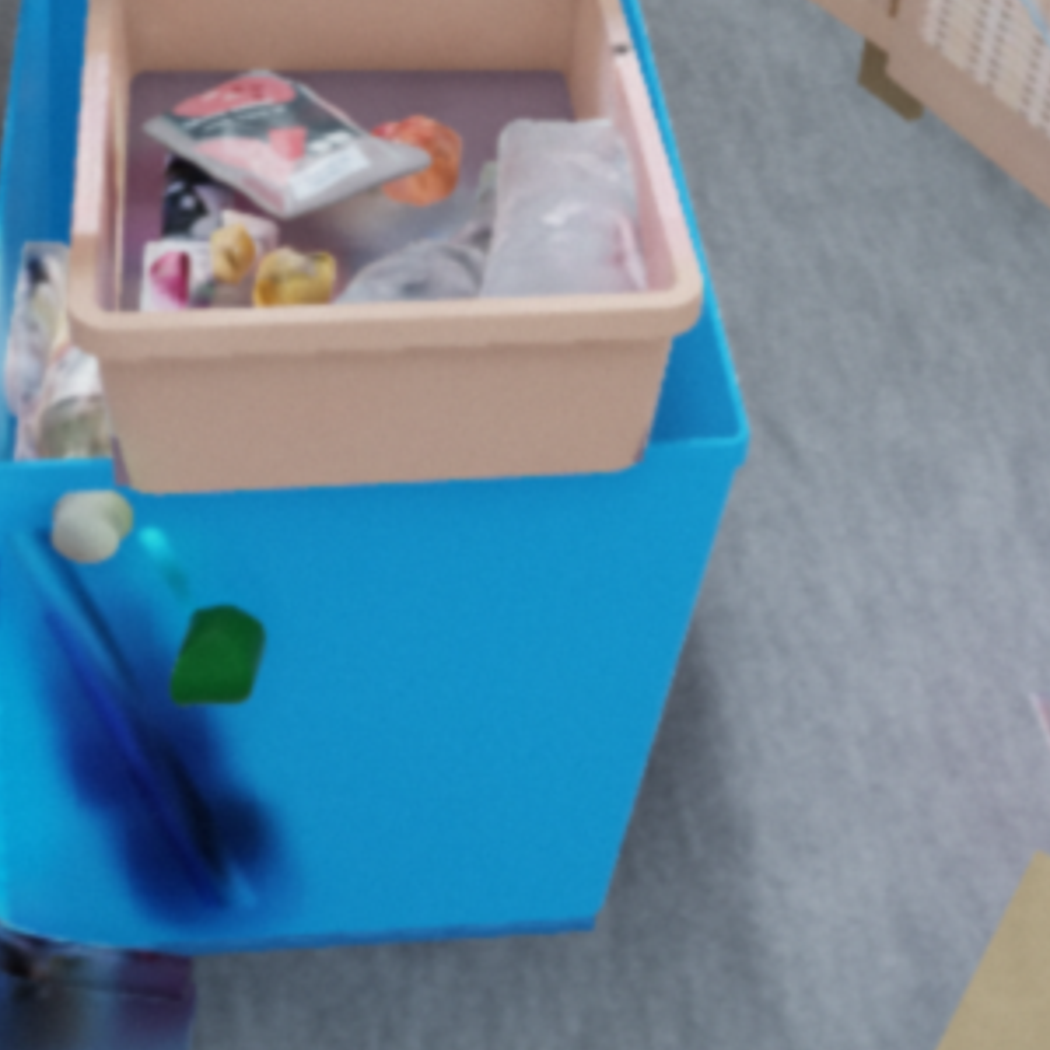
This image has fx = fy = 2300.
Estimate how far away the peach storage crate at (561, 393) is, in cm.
100.2
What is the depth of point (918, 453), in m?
1.583
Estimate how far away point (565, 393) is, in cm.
100.3
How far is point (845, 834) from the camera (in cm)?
132.4
